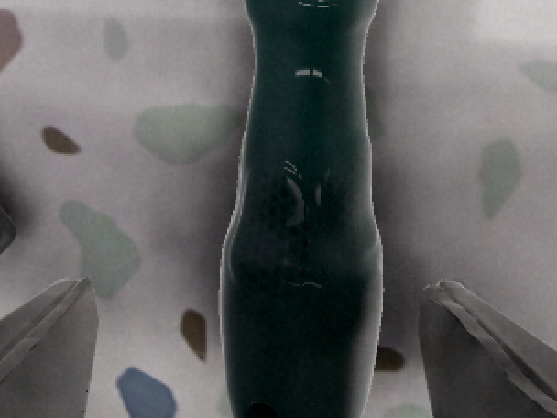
Input: Please report the distance between the lens and the spot at (504, 400). Answer in a sentence.
Output: From the lens, the spot at (504, 400) is about 0.106 meters away.
Input: I'm wondering how far the spot at (504, 400) is from the spot at (215, 189). Answer in a sentence.
Output: From the spot at (215, 189) to the spot at (504, 400) it is 0.073 meters.
Input: Which one is more distant from the lens: the spot at (330, 81) or the spot at (215, 189)? Answer in a sentence.
Output: Seen from the camera, of the spot at (330, 81) and the spot at (215, 189) the further one is the spot at (215, 189).
Input: Please tell me the depth of the spot at (312, 292) as seen from the camera. Answer in a sentence.
Output: Relative to the camera, the spot at (312, 292) sits at a depth of 0.137 meters.
Input: Tell me the distance from the viewpoint to the spot at (502, 65). Answer in a sentence.
Output: The distance from the camera to the spot at (502, 65) comes out to 0.143 meters.
